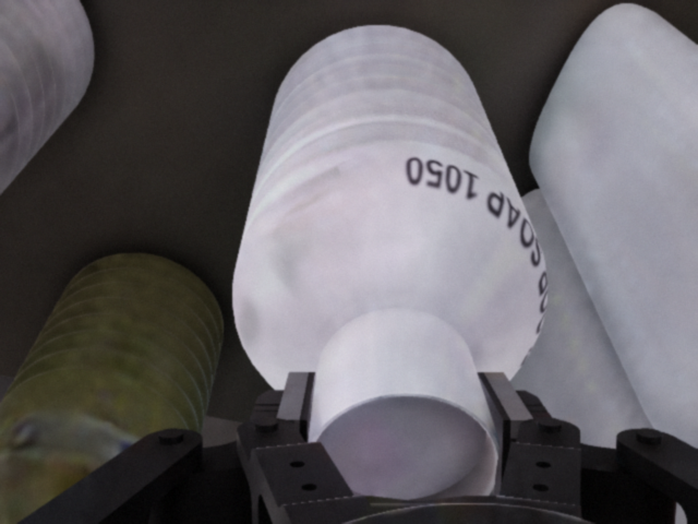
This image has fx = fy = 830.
### Which object, point 311,147 or point 430,73, has more distance to the camera?
point 430,73

### Which object, point 20,464 or point 447,449, has more distance to the camera?
point 20,464

### Which object, point 350,286 or point 464,509, has more distance to the camera?
point 350,286

### How far does the camera sit from point 694,420?
209 mm

